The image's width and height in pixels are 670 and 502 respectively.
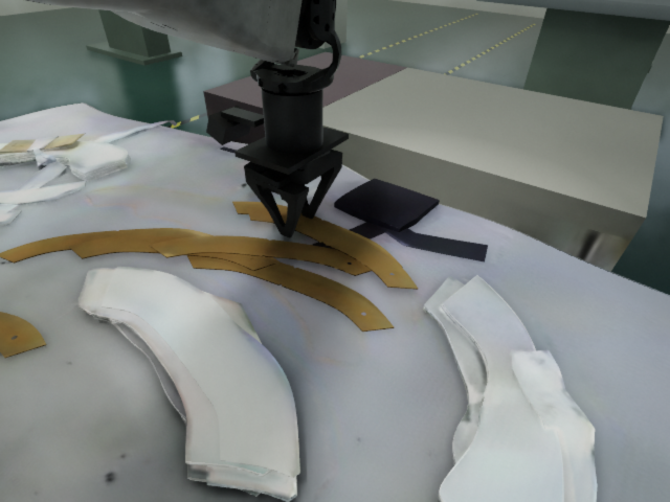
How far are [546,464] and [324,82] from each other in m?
0.329

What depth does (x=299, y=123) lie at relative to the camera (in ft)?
1.232

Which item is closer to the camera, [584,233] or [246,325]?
[246,325]

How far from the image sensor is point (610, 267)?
58.3cm

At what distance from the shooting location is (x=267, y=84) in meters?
0.357

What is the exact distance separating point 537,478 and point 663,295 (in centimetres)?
26.2

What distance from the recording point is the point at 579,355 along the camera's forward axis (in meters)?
0.342

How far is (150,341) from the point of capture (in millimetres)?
328

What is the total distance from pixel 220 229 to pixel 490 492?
36.0 centimetres

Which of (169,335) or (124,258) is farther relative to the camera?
(124,258)

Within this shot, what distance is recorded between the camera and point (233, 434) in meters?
0.269

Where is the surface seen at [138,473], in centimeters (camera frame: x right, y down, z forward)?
(-12.5, 14.1, 26.2)

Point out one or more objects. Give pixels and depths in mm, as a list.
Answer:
- tan curved template (311,288): 396 mm

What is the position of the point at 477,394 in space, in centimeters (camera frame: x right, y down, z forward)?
(10.5, 10.6, 30.4)

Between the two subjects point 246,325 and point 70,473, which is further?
point 246,325

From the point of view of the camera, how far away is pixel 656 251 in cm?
179.5

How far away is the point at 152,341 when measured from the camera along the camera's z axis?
12.93 inches

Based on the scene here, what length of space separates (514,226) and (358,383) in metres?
0.433
